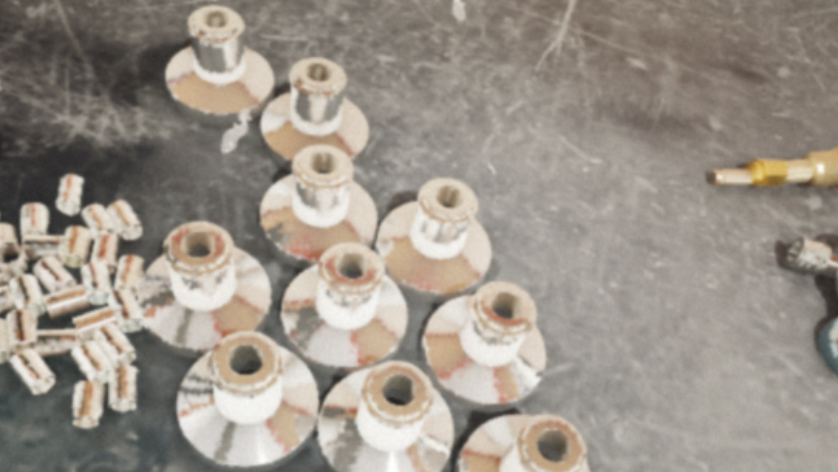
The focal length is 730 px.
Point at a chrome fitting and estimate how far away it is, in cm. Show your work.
Location: (218, 401)
Opposite edges: (198, 457), (297, 357)
Span in pixels = √((297 - 198)² + (457 - 357)²) = 141 px
Actual span ≈ 5.6 cm
Depth = focal length × actual span / span in pixels = 730 × 5.6 / 141 = 29.0 cm
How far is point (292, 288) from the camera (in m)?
0.32
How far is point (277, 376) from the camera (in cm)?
26.5
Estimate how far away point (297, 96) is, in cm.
35.0
